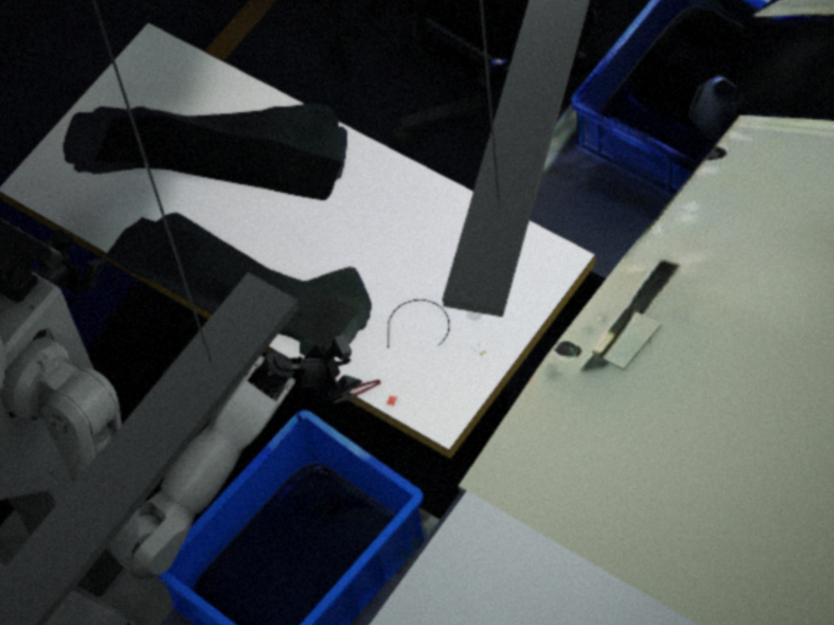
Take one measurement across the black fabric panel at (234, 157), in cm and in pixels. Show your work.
Actual size: about 11.0 cm
Edges: (229, 181), (239, 135)
Size in the image = sqrt((239 - 229)^2 + (181 - 135)^2) = 47 px
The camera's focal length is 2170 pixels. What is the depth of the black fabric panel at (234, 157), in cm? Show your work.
Distance = focal length * actual size / size in the image = 2170 * 11.0 / 47 = 507.9 cm
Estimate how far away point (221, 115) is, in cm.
493.8
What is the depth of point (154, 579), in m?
4.92
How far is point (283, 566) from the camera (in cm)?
454.5
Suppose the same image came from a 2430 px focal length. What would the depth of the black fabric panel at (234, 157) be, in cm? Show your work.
Distance = focal length * actual size / size in the image = 2430 * 11.0 / 47 = 568.7 cm
